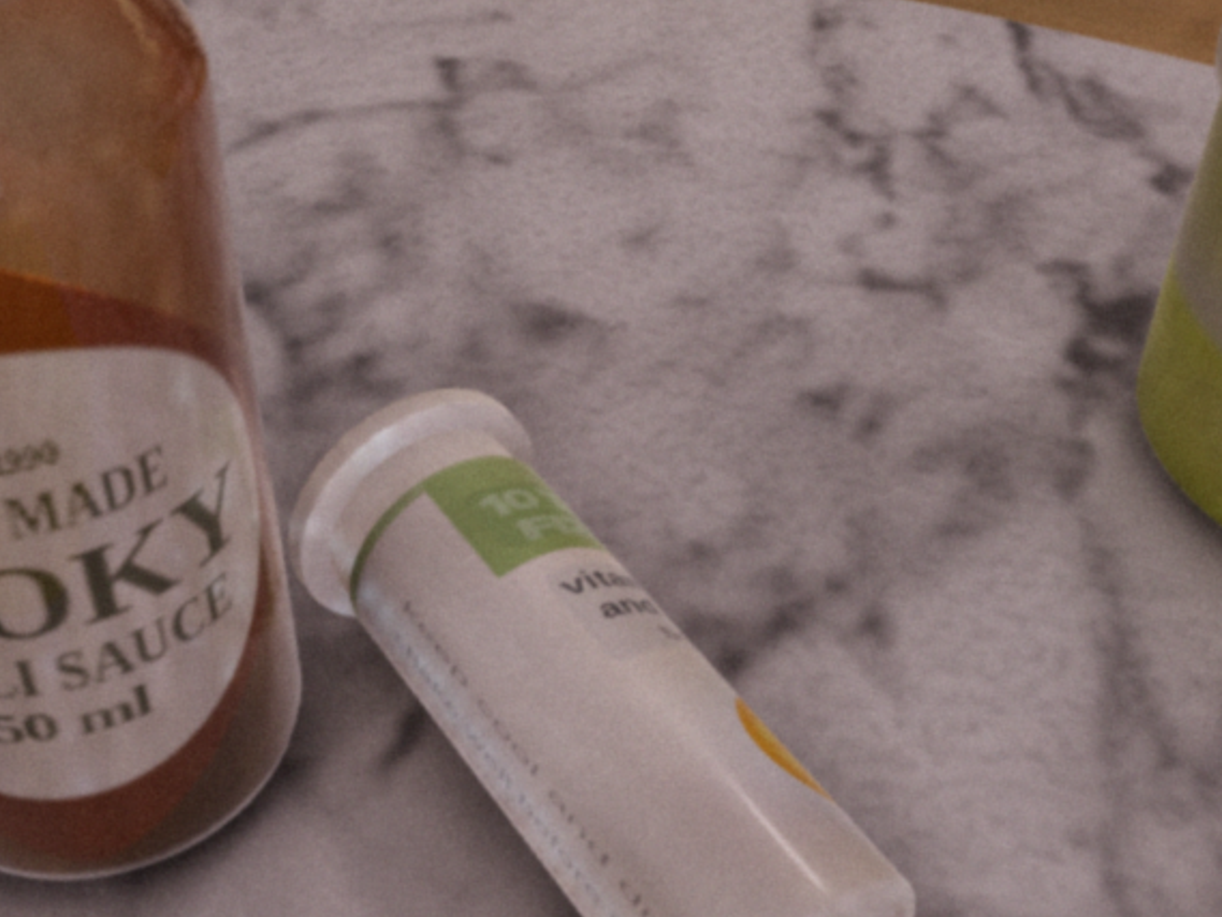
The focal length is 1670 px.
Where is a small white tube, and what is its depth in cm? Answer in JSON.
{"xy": [696, 823], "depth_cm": 17.1}
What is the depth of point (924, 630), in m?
0.23
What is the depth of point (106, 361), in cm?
15.3
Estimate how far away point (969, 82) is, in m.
0.36
